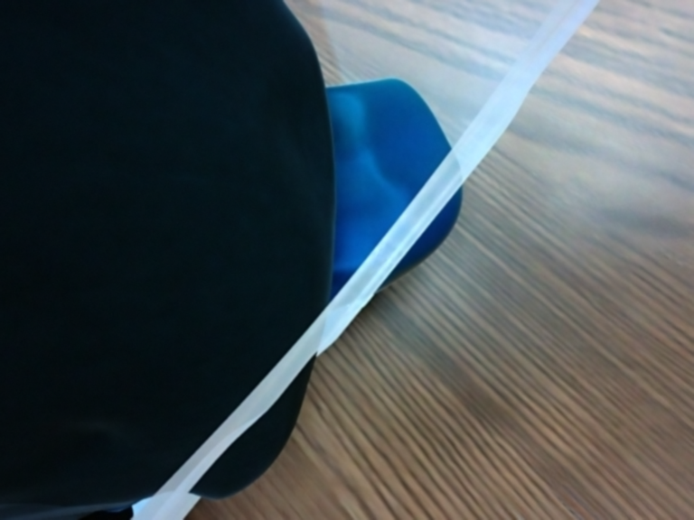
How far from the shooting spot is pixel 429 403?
0.114 meters

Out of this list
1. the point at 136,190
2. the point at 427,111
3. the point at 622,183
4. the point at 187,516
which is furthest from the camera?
the point at 187,516

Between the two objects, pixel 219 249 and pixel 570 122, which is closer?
pixel 219 249

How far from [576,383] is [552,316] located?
1.02 inches

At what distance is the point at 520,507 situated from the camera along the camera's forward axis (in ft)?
0.337

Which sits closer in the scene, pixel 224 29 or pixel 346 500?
pixel 224 29

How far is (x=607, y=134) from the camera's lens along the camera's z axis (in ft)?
0.342

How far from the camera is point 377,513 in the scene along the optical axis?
0.380 ft

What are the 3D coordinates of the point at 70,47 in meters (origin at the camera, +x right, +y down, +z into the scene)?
(-0.020, -0.016, 0.020)

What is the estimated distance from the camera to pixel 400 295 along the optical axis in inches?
4.72

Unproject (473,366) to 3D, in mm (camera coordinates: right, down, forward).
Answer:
(53, 44, 110)

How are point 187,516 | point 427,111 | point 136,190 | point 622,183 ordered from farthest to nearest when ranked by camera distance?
point 187,516
point 622,183
point 427,111
point 136,190

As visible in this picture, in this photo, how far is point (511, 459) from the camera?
0.343 ft

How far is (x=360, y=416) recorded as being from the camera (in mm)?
121

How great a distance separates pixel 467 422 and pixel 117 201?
0.436 ft

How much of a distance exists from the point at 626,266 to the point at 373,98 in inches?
4.44

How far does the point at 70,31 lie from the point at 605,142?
5.98 inches

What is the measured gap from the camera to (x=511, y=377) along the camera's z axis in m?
0.107

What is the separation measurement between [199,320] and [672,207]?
0.155 m

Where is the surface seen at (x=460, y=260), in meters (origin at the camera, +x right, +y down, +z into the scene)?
(0.049, 0.000, 0.115)

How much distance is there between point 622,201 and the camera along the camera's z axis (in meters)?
0.101

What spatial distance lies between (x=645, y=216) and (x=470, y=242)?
2.42 inches

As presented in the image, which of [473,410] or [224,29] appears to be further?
[473,410]
